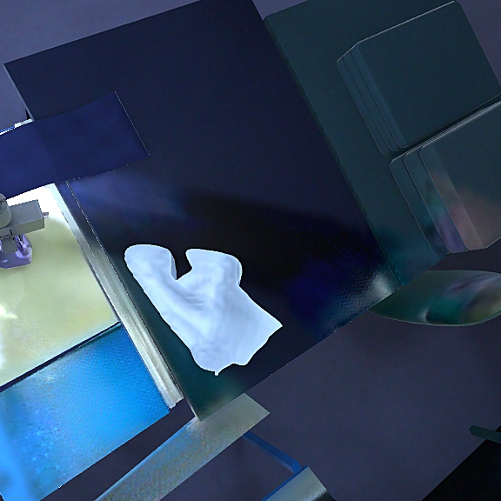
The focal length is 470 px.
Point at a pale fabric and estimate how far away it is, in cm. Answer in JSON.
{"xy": [222, 308], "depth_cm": 125.7}
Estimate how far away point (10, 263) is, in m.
1.127
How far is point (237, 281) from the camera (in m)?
1.284
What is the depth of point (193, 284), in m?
1.273
